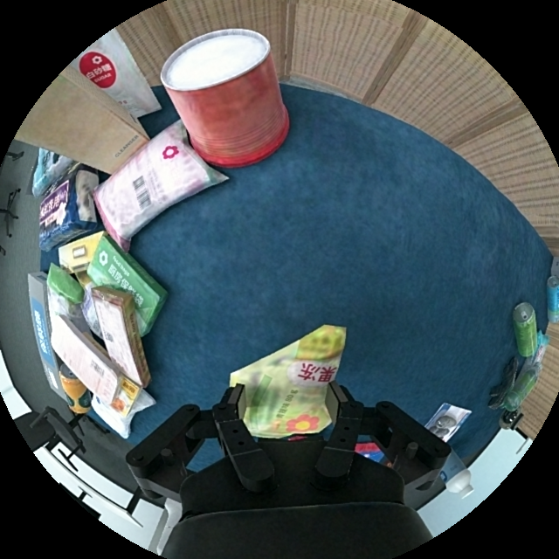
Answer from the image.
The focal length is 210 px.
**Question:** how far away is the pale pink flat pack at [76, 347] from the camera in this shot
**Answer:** 180 millimeters

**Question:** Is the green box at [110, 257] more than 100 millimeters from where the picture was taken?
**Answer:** yep

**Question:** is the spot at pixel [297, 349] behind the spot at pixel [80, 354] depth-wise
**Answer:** nope

